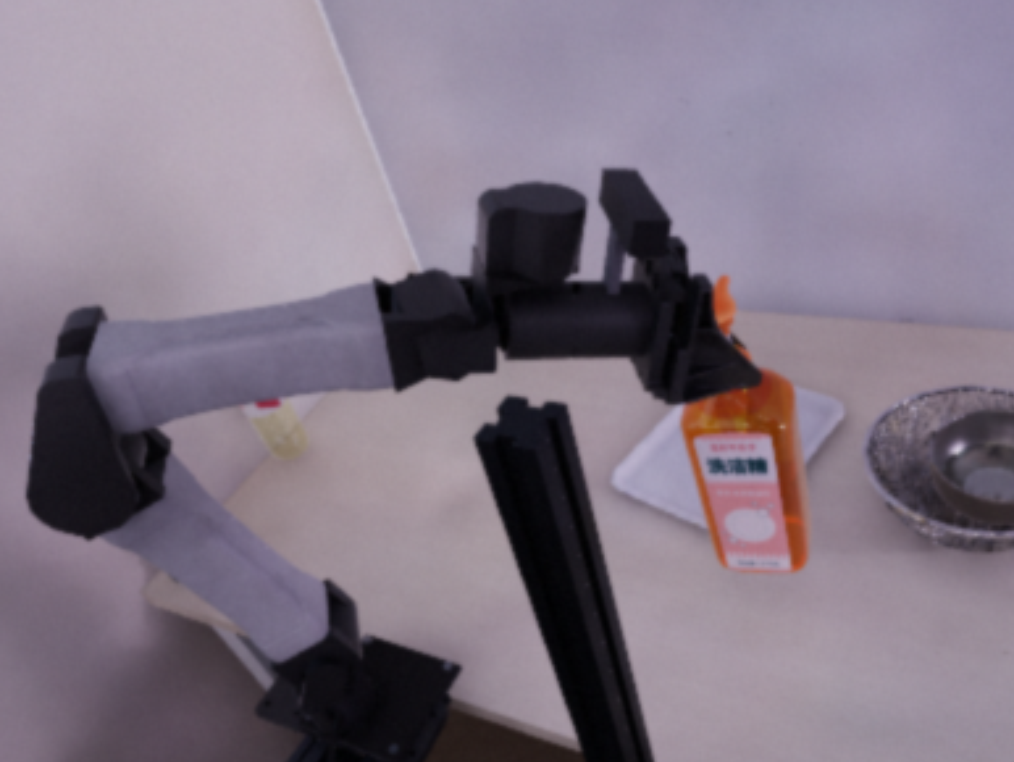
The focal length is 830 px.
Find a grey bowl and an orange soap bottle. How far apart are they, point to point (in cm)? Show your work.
Grey bowl: at (970, 448), depth ~ 88.5 cm
Orange soap bottle: at (747, 461), depth ~ 68.2 cm
Offset in the image plane ~ 28.2 cm
Depth offset = 88.5 - 68.2 = 20.3 cm
Distance = sqrt(offset in the image plane**2 + depth offset**2) = sqrt(28.2**2 + 20.3**2) = 34.7 cm
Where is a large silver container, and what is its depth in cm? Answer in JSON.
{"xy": [907, 516], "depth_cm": 80.1}
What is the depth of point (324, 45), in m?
1.184
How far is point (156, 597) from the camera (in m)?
1.028
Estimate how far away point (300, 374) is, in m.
0.551
